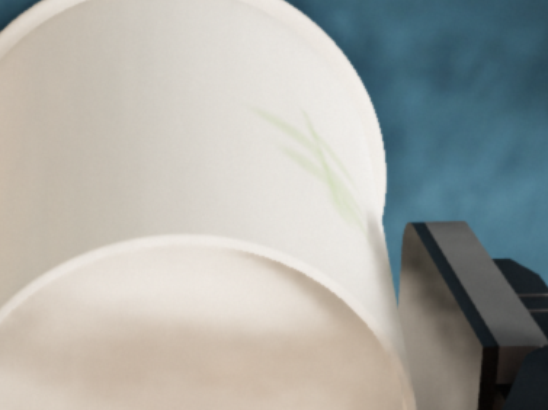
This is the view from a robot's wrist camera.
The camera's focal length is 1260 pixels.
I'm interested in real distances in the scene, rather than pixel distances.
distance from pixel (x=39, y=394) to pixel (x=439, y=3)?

0.103 m.

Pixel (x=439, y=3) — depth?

0.206 m.

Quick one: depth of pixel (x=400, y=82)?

0.210 m.

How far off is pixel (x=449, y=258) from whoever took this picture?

0.142 m.

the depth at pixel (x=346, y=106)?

0.195 m.

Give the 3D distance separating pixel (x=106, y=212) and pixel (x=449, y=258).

0.039 m.

